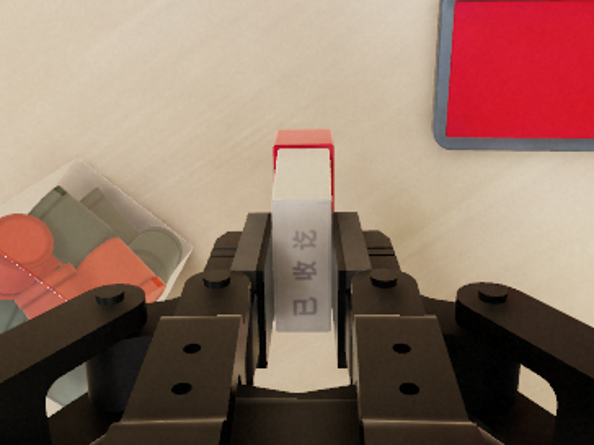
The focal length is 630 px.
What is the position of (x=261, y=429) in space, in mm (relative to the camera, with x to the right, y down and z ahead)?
(-4, 26, 80)

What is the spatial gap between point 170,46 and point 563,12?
0.658 ft

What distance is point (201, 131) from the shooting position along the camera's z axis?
1.131ft

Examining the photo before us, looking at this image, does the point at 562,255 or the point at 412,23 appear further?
the point at 562,255

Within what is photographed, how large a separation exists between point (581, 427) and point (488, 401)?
0.02 m

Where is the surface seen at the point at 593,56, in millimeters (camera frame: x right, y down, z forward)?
(148, -84, 312)

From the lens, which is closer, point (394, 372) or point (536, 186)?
point (394, 372)

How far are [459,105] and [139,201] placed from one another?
185 mm

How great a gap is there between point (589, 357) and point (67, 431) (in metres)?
0.08

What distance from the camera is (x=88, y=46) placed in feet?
1.09

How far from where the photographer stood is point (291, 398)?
3.42 inches

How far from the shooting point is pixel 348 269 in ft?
0.41

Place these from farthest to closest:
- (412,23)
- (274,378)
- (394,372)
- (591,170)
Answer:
(274,378) > (591,170) > (412,23) > (394,372)

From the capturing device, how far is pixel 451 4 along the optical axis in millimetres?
308

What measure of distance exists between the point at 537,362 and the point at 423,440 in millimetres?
38

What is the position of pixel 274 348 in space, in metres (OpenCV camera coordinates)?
(-0.013, 0.076, 0.389)

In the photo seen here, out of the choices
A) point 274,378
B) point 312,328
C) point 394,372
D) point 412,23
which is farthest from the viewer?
point 274,378

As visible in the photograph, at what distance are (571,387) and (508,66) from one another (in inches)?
10.09

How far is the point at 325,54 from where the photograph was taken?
0.33 meters

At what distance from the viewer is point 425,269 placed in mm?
366

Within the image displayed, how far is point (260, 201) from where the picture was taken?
357 mm

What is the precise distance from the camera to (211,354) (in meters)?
0.09

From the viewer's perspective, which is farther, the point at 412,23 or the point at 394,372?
the point at 412,23
